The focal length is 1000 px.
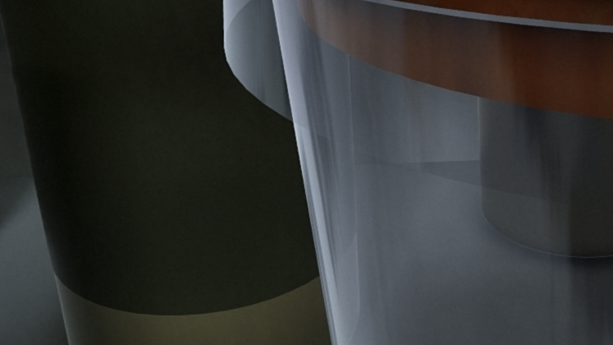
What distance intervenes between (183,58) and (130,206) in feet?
0.12

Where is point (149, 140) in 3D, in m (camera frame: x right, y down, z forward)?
(-0.032, -0.007, 0.202)

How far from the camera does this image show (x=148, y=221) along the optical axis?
21.1cm

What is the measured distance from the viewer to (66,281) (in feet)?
0.77

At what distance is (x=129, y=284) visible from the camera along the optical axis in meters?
0.22

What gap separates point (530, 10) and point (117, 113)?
0.492 feet

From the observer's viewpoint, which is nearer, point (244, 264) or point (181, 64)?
point (181, 64)

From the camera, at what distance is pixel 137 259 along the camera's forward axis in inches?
8.50

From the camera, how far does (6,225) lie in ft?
1.08

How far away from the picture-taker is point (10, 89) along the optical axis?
346 millimetres

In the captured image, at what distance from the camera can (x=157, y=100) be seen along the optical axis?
19.9 cm

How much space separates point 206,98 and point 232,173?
0.70 inches

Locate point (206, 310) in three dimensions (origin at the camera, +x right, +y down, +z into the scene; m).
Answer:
(-0.022, 0.030, 0.220)

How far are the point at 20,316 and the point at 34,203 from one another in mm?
69

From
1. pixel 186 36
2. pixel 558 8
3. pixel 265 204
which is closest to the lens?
pixel 558 8

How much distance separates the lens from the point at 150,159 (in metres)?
0.20

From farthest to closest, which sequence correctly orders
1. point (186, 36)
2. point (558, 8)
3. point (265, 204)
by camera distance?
point (265, 204), point (186, 36), point (558, 8)

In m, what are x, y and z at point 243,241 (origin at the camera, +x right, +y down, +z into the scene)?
(-0.014, 0.015, 0.215)

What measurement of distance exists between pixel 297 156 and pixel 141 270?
42mm

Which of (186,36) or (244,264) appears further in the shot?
(244,264)

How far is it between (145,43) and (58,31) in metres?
0.02

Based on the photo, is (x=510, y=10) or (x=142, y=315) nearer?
(x=510, y=10)

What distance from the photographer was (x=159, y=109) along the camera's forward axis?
7.85 inches
